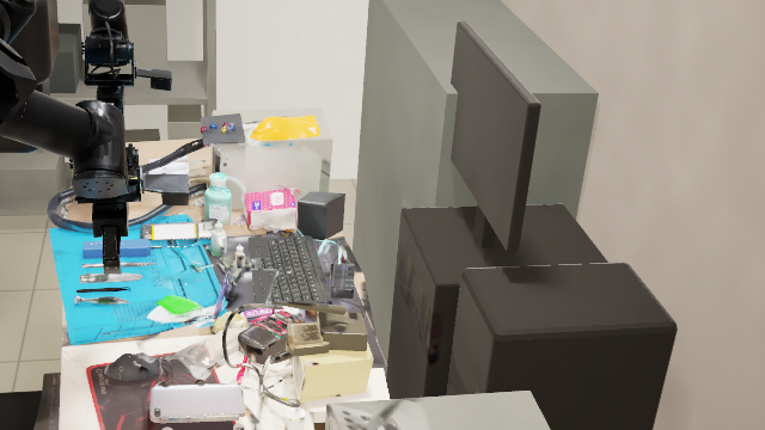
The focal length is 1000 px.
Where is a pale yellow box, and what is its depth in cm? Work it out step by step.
Position in the image: (318, 369)
Edges: (319, 400), (325, 304)
Apparent size = sqrt((325 - 319)^2 + (400 - 304)^2) = 96 px
Physical size: about 16.5 cm
Distance from the camera = focal length * physical size / apparent size = 1000 * 16.5 / 96 = 171.9 cm
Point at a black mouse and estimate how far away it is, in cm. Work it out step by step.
Position in the image: (140, 364)
Edges: (105, 368), (161, 364)
Apparent size = sqrt((161 - 105)^2 + (368 - 364)^2) = 56 px
Physical size: about 9.3 cm
Distance from the camera = focal length * physical size / apparent size = 1000 * 9.3 / 56 = 166.1 cm
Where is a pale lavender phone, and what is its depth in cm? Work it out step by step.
Position in the image: (218, 403)
Edges: (150, 402), (243, 399)
Apparent size = sqrt((243 - 150)^2 + (402 - 399)^2) = 93 px
Physical size: about 14.8 cm
Distance from the camera = focal length * physical size / apparent size = 1000 * 14.8 / 93 = 159.1 cm
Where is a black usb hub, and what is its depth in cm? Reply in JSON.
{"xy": [341, 287], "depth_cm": 201.0}
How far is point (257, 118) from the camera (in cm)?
235.0
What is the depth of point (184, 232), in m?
2.18
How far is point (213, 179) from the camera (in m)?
2.19
